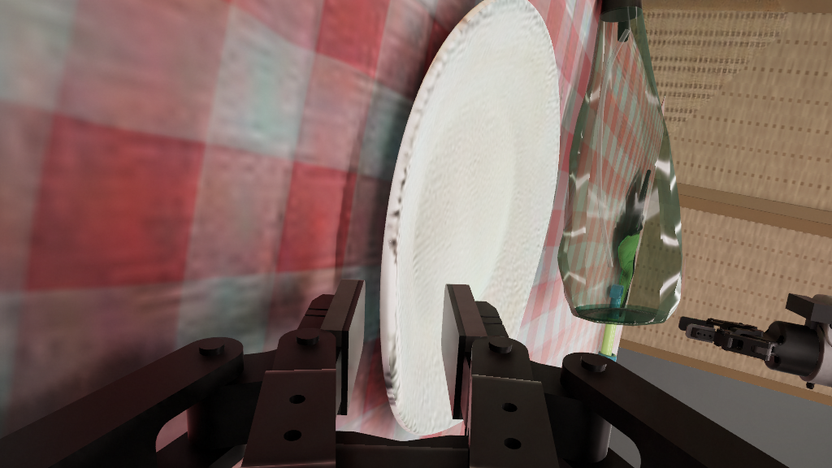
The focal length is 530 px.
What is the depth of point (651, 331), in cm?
159.9
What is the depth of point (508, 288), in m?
0.322
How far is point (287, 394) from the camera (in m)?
0.084
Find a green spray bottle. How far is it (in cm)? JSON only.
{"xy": [618, 159], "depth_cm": 38.8}
